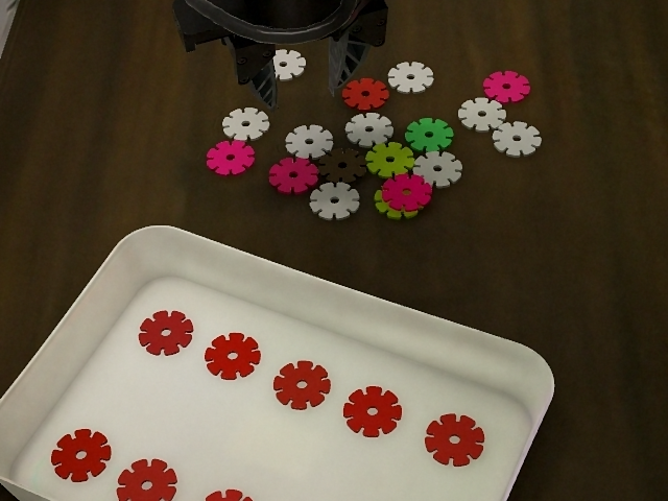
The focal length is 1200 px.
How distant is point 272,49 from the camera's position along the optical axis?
0.665 m

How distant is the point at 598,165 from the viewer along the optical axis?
779 mm

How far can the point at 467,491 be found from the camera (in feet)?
2.050

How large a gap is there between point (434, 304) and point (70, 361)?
0.213 metres

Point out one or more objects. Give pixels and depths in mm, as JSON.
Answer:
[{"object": "white snowflake block", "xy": [446, 160], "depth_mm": 784}, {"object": "white storage tray", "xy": [508, 386], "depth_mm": 657}, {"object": "red snowflake block", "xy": [379, 90], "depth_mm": 831}, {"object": "pink snowflake block", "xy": [311, 172], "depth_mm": 782}]

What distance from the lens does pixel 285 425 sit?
65.6 cm

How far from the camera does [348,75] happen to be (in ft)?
2.399

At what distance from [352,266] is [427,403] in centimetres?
11.0

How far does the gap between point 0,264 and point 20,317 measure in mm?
47

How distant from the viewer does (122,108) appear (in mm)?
834

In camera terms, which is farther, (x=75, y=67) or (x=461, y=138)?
(x=75, y=67)

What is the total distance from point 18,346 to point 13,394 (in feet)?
0.234

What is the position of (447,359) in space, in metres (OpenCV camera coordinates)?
(0.063, 0.061, 0.665)

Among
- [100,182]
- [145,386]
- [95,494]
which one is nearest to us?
[95,494]

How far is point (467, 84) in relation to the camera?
32.90 inches

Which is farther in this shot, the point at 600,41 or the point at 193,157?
the point at 600,41

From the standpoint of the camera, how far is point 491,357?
0.650m

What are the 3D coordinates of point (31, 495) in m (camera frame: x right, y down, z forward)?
(-0.151, 0.122, 0.598)
